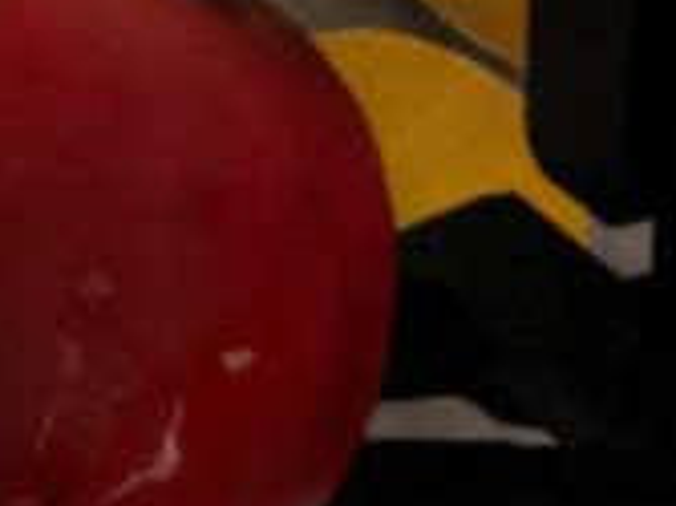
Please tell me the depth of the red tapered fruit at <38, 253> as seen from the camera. 0.138 m from the camera.
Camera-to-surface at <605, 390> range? Close to 0.210 m.
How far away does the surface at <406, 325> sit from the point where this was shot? Around 0.230 m.
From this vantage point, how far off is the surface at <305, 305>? Its depth is about 0.151 m.
